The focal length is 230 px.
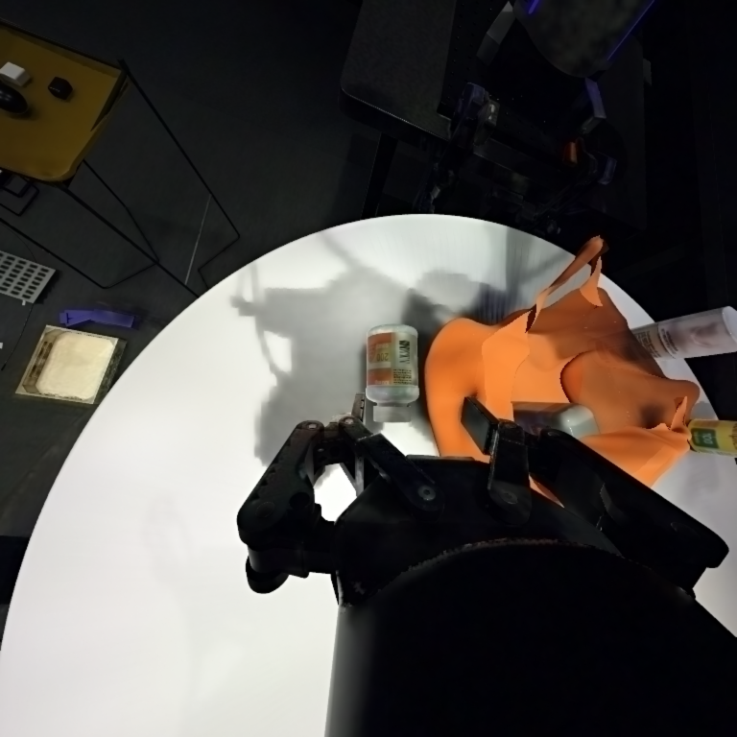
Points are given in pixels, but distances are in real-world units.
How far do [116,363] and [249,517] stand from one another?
1.543 meters

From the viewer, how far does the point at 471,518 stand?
7.0 cm

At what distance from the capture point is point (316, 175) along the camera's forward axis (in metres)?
1.442

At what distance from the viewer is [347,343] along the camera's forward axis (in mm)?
270

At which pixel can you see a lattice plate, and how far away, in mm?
(15, 283), 1022 mm

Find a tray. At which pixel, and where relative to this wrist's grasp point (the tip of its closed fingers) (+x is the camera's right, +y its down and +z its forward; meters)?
(78, 355), offset (-1.384, -0.086, 0.885)

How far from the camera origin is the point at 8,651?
0.603 feet

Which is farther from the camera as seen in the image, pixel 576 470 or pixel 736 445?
pixel 736 445

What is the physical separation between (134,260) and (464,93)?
1.584 m

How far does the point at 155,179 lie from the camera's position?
1.234m

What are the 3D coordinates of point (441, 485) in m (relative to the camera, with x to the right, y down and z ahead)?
(0.027, 0.042, 0.083)

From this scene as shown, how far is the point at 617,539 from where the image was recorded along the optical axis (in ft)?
0.235

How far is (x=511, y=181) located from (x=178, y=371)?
565 mm

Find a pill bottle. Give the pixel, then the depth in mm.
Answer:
(392, 380), 217 mm

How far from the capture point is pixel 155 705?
19.6 centimetres

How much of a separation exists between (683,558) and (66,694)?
0.418 m

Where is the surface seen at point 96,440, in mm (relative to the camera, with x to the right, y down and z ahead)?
(-255, 68, 213)

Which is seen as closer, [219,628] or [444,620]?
[444,620]

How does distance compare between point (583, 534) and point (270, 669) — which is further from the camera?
point (270, 669)

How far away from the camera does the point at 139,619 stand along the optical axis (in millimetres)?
202
